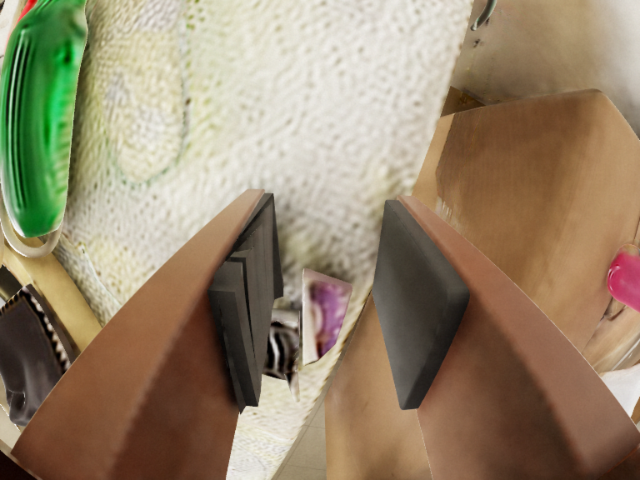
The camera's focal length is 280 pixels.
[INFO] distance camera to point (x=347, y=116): 2.4 inches.
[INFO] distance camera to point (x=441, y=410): 1.2 inches.
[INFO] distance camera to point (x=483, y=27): 15.1 inches.
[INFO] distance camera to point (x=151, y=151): 2.4 inches.
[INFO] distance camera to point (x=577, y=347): 11.3 inches.
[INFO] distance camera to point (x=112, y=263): 2.8 inches.
